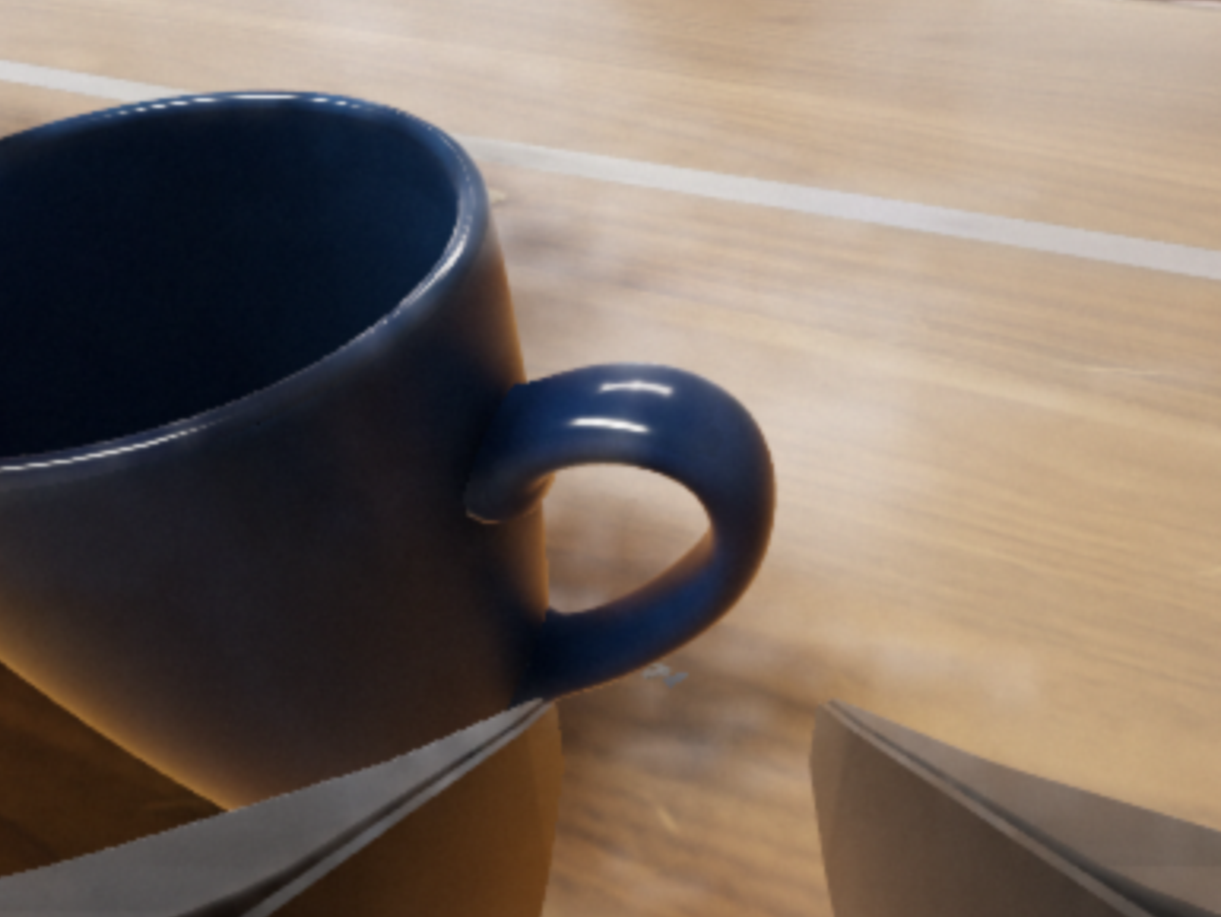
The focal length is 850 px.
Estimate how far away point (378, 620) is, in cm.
10.7
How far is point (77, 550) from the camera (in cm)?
8.1
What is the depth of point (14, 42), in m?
0.44
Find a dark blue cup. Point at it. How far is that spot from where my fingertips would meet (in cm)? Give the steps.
Where the fingertips would meet: at (687, 730), depth ≈ 10.0 cm
Dark blue cup: at (267, 331), depth ≈ 15.7 cm
Forward = object depth − fingertip depth = 15.7 − 10.0 = 5.7 cm
Right of the fingertips ≈ -7.7 cm
Down from the fingertips ≈ -5.8 cm
Distance = √(forward² + right² + down²) = √(5.7² + (-7.7)² + (-5.8)²) = 11.2 cm
